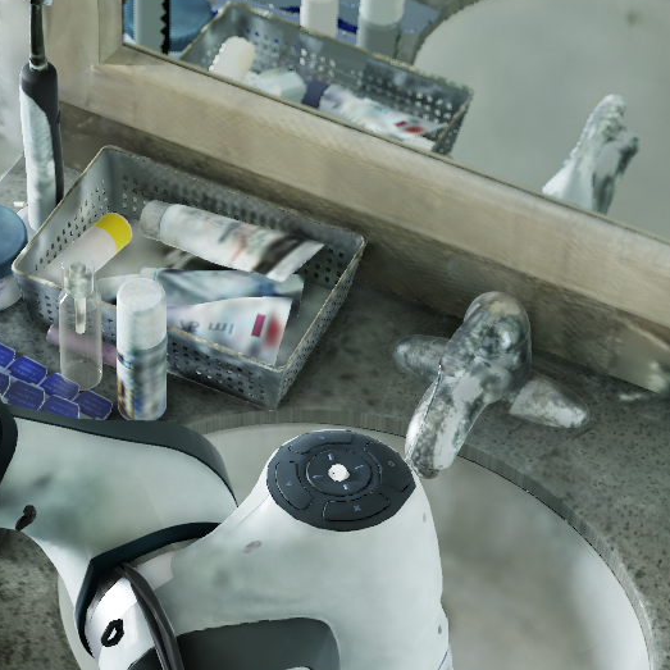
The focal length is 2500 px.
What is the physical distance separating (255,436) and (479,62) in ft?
1.090

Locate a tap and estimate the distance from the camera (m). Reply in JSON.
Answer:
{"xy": [482, 329], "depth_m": 1.736}

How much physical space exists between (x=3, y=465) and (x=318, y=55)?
66.0 cm

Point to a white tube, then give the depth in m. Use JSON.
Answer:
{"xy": [249, 240], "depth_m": 1.880}

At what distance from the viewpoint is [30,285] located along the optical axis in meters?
1.841

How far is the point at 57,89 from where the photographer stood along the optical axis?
1.819 metres

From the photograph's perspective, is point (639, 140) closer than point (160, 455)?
No

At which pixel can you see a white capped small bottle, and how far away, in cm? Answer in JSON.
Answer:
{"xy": [137, 391], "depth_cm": 179.1}

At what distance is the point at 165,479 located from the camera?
4.118 feet

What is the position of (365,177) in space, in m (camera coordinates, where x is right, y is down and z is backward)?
(0.023, -0.116, -1.836)

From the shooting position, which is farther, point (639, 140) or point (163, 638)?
point (639, 140)

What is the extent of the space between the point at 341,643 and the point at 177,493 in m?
0.112

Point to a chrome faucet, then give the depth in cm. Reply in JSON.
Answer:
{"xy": [475, 391], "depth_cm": 175.9}

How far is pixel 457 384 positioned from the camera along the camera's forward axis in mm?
1758

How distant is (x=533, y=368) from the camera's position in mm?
1873

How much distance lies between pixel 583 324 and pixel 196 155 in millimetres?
324

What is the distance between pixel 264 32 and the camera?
1807 millimetres

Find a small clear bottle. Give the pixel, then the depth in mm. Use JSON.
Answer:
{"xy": [73, 364], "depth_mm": 1814}

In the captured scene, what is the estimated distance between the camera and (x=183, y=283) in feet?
6.143

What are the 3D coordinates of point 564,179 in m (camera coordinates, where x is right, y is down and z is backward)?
(0.163, -0.110, -1.771)

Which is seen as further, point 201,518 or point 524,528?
point 524,528

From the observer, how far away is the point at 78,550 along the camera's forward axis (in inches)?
49.16
